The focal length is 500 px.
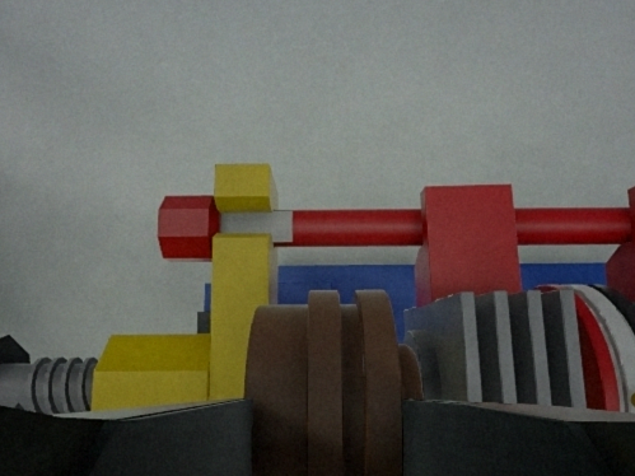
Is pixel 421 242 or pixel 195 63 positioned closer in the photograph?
pixel 421 242

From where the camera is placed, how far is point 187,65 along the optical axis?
1.143ft

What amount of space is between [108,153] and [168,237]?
21.7 centimetres

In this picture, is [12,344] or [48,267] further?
[48,267]

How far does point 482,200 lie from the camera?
148 mm

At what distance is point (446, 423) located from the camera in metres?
0.055

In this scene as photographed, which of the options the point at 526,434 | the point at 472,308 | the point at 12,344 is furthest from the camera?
the point at 12,344

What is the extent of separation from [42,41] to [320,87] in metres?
0.195

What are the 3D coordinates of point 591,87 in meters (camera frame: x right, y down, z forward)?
(0.186, -0.102, 0.344)

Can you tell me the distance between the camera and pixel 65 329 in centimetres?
31.4

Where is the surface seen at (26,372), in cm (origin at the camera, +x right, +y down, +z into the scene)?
(-8.7, 4.0, 14.9)

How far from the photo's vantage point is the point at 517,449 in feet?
0.122

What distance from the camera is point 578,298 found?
0.138 m

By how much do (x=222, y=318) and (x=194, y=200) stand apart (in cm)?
4.0

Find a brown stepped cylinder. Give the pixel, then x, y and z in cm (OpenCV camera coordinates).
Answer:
[348, 437], at (0.5, 3.2, 8.1)

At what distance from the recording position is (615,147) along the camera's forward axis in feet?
1.102

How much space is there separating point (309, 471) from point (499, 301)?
6.0 centimetres

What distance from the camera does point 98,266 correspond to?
0.322m
